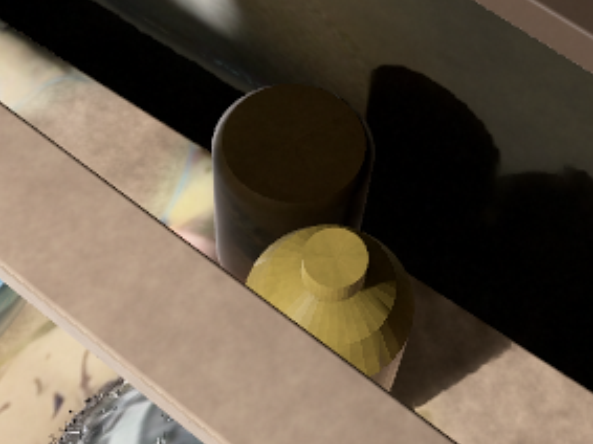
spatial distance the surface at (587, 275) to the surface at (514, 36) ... 0.202m.
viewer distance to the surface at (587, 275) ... 0.618m.
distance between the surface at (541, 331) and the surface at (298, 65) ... 0.272m.
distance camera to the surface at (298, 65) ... 0.634m.
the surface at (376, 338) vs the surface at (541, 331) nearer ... The surface at (376, 338).
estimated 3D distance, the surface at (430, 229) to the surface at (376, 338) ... 0.312m.
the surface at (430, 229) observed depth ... 0.698m.
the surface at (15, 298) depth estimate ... 0.507m.
